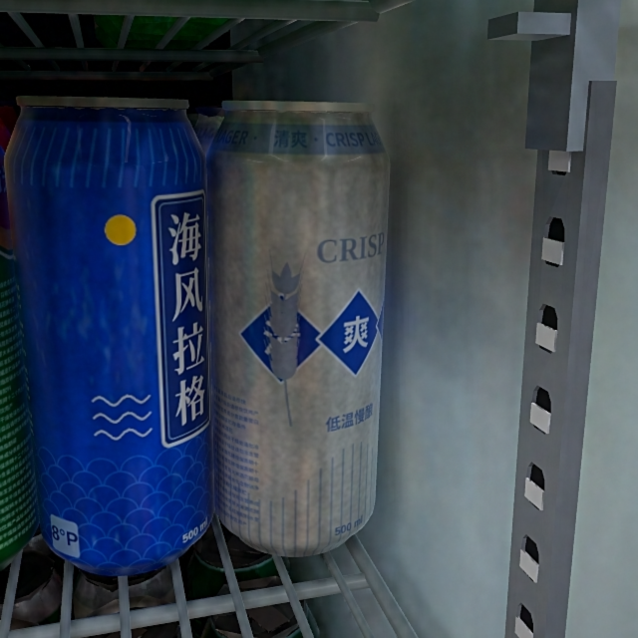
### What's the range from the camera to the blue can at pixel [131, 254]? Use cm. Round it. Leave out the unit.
23

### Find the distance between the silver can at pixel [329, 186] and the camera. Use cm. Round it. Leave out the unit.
23

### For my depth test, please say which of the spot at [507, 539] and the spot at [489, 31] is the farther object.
spot at [507, 539]

